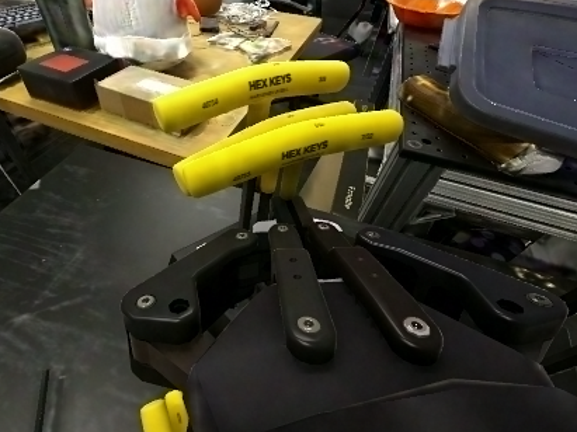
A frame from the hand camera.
depth of the black box @ (72, 63):
400 millimetres
depth of the spot at (441, 366):
79 millimetres
depth of the dark plastic container @ (527, 87):
382 millimetres
depth of the white plush toy @ (150, 38):
437 millimetres
